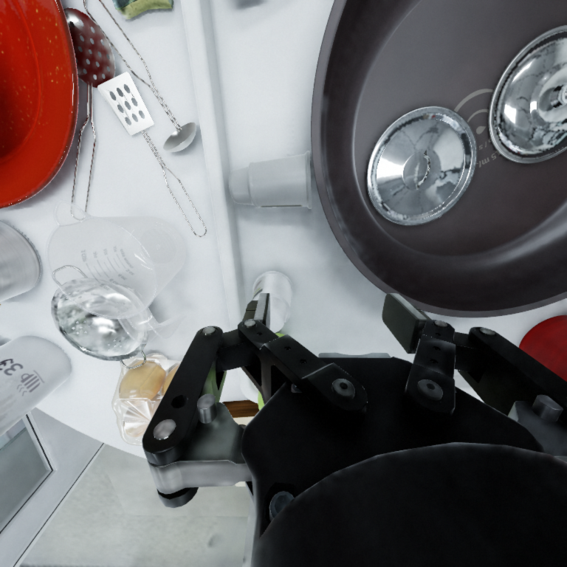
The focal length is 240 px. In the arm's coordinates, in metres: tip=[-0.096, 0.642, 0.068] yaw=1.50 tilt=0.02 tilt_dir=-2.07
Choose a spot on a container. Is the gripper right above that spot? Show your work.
Container: pixel (293, 172)
Where the gripper would land: (311, 262)
Offset right in the image: about -0.022 m
Offset up in the image: about 0.087 m
Image right, in the arm's axes = (cos(yaw), sin(yaw)) = (cos(1.50), sin(1.50)) = (0.071, 0.997)
Image up, in the arm's axes = (-sin(yaw), cos(yaw)) = (-0.997, 0.071)
Move = offset right * image right + offset up * image up = -0.022 * (0.071, 0.997) + 0.087 * (-0.997, 0.071) = (-0.088, -0.016) m
New position = tip + move = (-0.096, 0.642) + (-0.088, -0.016) = (-0.184, 0.626) m
Length of the move = sqrt((-0.088)^2 + (-0.016)^2) = 0.089 m
Lined up (within 0.02 m)? 0.089 >= 0.02, so no
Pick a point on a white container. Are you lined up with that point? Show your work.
White container: pixel (271, 284)
Where the gripper would land: (311, 262)
Offset right in the image: about -0.042 m
Offset up in the image: about -0.014 m
Image right, in the arm's axes = (cos(yaw), sin(yaw)) = (cos(1.50), sin(1.50)) = (0.071, 0.997)
Image up, in the arm's axes = (-sin(yaw), cos(yaw)) = (-0.997, 0.071)
Move = offset right * image right + offset up * image up = -0.042 * (0.071, 0.997) + (-0.014) * (-0.997, 0.071) = (0.011, -0.043) m
New position = tip + move = (-0.096, 0.642) + (0.011, -0.043) = (-0.085, 0.599) m
Length of the move = sqrt(0.011^2 + (-0.043)^2) = 0.044 m
Lined up (within 0.02 m)? 0.044 >= 0.02, so no
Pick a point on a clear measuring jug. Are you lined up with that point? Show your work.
Clear measuring jug: pixel (82, 264)
Where the gripper would land: (311, 262)
Offset right in the image: about -0.205 m
Offset up in the image: about 0.013 m
Image right, in the arm's axes = (cos(yaw), sin(yaw)) = (cos(1.50), sin(1.50)) = (0.071, 0.997)
Image up, in the arm's axes = (-sin(yaw), cos(yaw)) = (-0.997, 0.071)
Move = offset right * image right + offset up * image up = -0.205 * (0.071, 0.997) + 0.013 * (-0.997, 0.071) = (-0.028, -0.203) m
New position = tip + move = (-0.096, 0.642) + (-0.028, -0.203) = (-0.124, 0.439) m
Length of the move = sqrt((-0.028)^2 + (-0.203)^2) = 0.205 m
Lined up (within 0.02 m)? 0.205 >= 0.02, so no
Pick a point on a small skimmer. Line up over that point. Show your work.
Small skimmer: pixel (74, 32)
Where the gripper would land: (311, 262)
Offset right in the image: about -0.197 m
Offset up in the image: about 0.190 m
Image right, in the arm's axes = (cos(yaw), sin(yaw)) = (cos(1.50), sin(1.50)) = (0.071, 0.997)
Image up, in the arm's axes = (-sin(yaw), cos(yaw)) = (-0.997, 0.071)
Move = offset right * image right + offset up * image up = -0.197 * (0.071, 0.997) + 0.190 * (-0.997, 0.071) = (-0.203, -0.183) m
New position = tip + move = (-0.096, 0.642) + (-0.203, -0.183) = (-0.299, 0.459) m
Length of the move = sqrt((-0.203)^2 + (-0.183)^2) = 0.273 m
Lined up before the move (within 0.02 m)? 0.273 >= 0.02, so no
